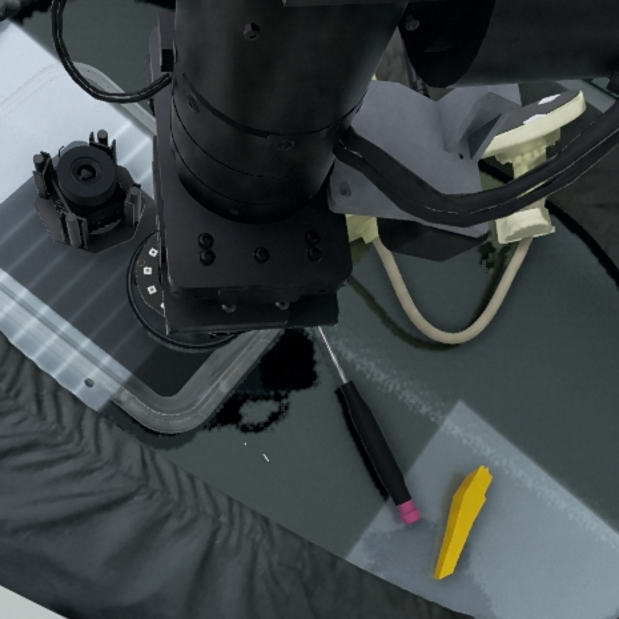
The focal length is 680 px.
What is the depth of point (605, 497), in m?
0.420
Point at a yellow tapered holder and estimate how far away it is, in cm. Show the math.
Pixel: (461, 506)
Endpoints: (434, 576), (483, 465)
Size in pixels = sqrt((483 - 434)^2 + (576 - 465)^2) = 121 px
Real size: about 6.8 cm
Depth = focal length * real size / size in pixels = 680 * 6.8 / 121 = 38.2 cm
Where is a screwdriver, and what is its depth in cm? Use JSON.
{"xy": [365, 425], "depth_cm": 38.6}
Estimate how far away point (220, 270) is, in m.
0.235
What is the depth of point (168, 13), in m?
0.200
